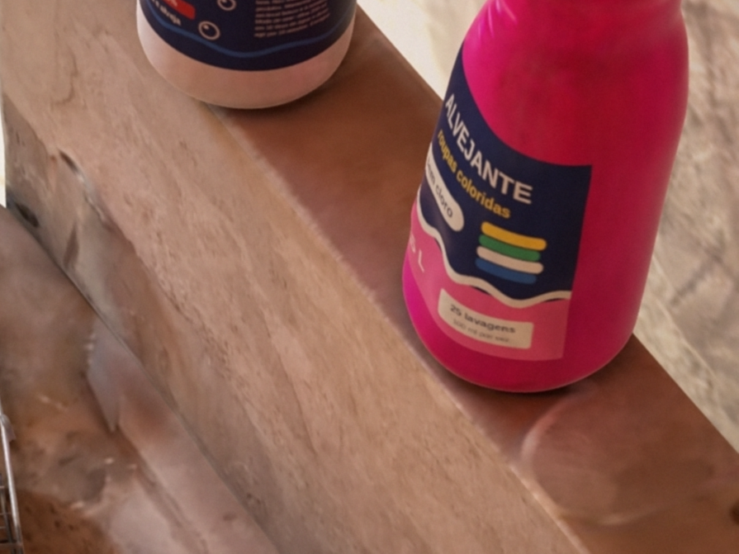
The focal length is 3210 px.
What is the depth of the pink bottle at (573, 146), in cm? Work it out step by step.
Actual span: about 10.0 cm
Edge pixels: (439, 115), (671, 170)
Span in the image = sqrt((671 - 439)^2 + (170 - 115)^2) = 238 px
Distance = focal length * actual span / span in the image = 3210 * 10.0 / 238 = 134.9 cm
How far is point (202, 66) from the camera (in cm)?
149.6
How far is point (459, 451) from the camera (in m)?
1.426
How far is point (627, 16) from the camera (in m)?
1.256
